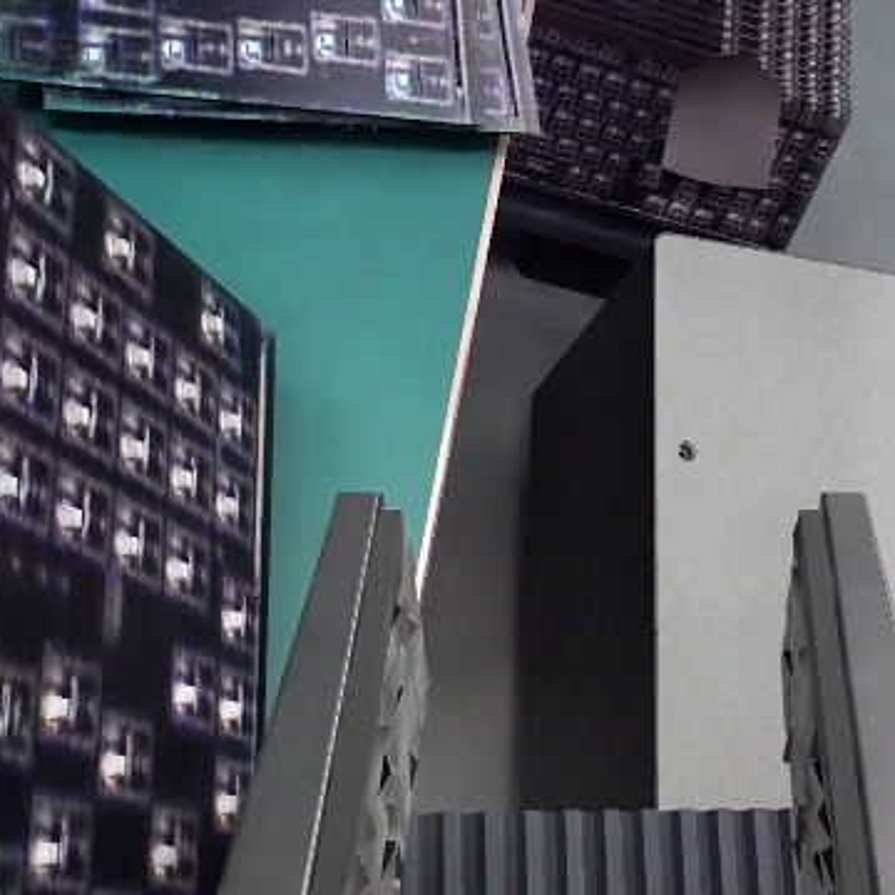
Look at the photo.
Input: Question for the scene: gripper goes 50 millimeters ahead in its facing direction — is the spot at (610, 871) still beyond it? Reply YES or NO.
Output: YES.
Input: What's the straight-line gap from fingertip to the spot at (58, 105)?
Output: 284 millimeters.
